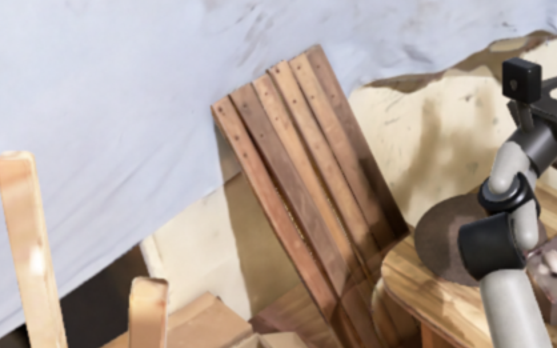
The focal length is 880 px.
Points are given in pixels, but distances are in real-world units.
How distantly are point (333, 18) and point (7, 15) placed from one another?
0.476 meters

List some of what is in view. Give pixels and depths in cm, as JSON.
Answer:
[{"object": "leaning slat", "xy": [383, 199], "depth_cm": 132.0}]

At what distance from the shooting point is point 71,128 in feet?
3.503

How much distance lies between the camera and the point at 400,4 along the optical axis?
1.284m

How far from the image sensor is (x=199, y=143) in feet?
3.952

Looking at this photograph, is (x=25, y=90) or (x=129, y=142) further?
(x=129, y=142)

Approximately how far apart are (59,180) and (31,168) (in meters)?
0.471

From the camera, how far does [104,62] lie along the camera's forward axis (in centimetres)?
104.7

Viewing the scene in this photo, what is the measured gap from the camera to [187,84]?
3.736 feet

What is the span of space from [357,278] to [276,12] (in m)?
0.406

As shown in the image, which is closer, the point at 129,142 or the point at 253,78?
the point at 129,142

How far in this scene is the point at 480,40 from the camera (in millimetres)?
1332

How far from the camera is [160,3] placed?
1.052 meters

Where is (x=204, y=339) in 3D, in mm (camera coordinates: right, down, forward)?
(-106, 239, 1276)

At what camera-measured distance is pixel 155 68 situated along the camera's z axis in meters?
1.096

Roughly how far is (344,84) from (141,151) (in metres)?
0.349

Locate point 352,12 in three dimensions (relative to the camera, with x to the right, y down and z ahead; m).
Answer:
(0.107, -0.232, 1.262)

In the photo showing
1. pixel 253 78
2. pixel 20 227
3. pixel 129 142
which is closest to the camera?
pixel 20 227
